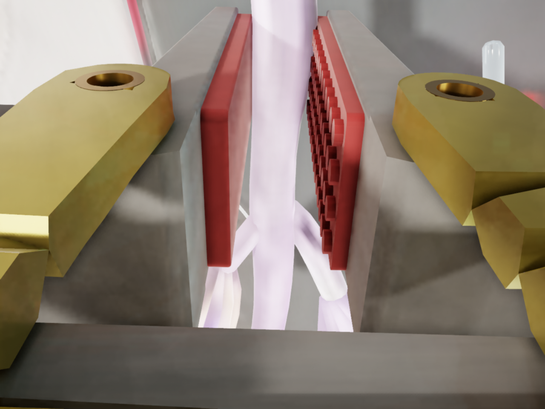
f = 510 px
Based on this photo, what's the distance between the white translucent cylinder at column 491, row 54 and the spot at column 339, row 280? The vector from the white translucent cylinder at column 491, row 54 to the spot at column 339, row 280 has a length of 0.083 meters.
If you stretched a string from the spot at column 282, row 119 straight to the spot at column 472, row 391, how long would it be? The actual distance between the spot at column 282, row 119 and the spot at column 472, row 391 is close to 0.087 meters.
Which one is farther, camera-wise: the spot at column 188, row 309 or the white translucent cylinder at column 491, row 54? Of the spot at column 188, row 309 and the white translucent cylinder at column 491, row 54, the more distant from the viewpoint is the white translucent cylinder at column 491, row 54.
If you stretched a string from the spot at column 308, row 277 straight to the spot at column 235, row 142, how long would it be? Taking depth into account, the spot at column 308, row 277 and the spot at column 235, row 142 are 0.157 meters apart.
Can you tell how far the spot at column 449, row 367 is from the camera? The range from the camera to the spot at column 449, row 367 is 0.025 meters.
